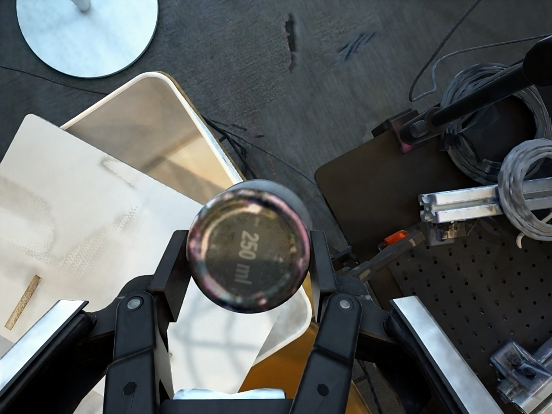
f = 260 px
Q1. how wide would u say the tapered cylindrical container is
A: 3.4 inches
B: 2.1 inches
A1. B

